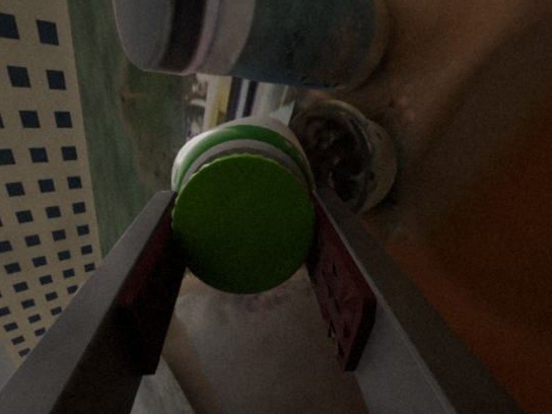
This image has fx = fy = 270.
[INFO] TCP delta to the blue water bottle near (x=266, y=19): Right 0.4 inches / up 2.2 inches / forward 3.2 inches.
